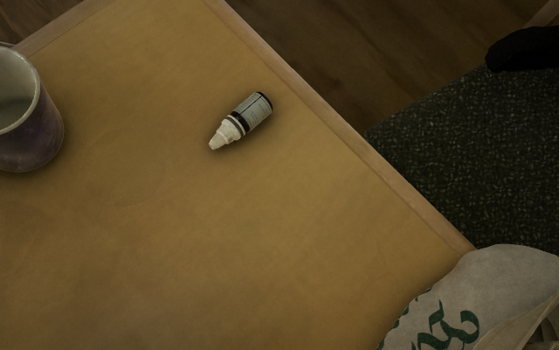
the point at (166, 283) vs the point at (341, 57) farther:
The point at (341, 57)
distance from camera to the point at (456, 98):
0.939 metres
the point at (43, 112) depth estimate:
0.456 metres
